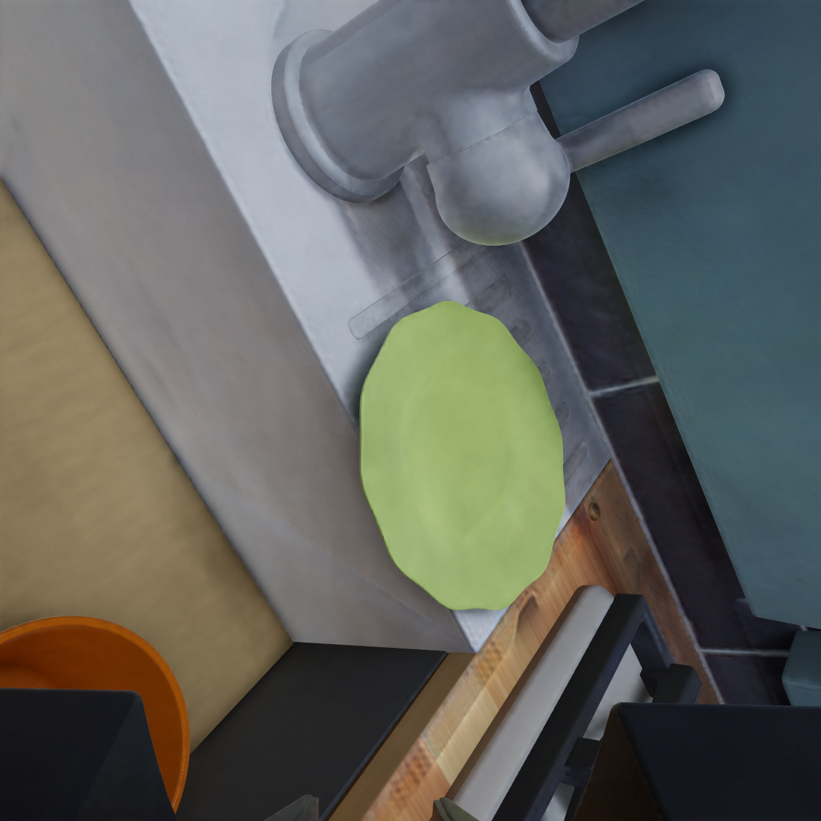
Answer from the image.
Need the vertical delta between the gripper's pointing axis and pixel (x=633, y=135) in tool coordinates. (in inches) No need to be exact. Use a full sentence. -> Looking through the wrist camera, the vertical separation between the gripper's forward line and pixel (x=633, y=135) is 5 inches up.
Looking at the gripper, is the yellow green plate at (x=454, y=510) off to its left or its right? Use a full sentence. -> The yellow green plate at (x=454, y=510) is positioned to the gripper's right.
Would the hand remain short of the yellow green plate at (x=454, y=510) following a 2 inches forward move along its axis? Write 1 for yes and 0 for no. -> 1
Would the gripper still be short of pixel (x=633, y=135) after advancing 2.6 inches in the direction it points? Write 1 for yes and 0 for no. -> 1
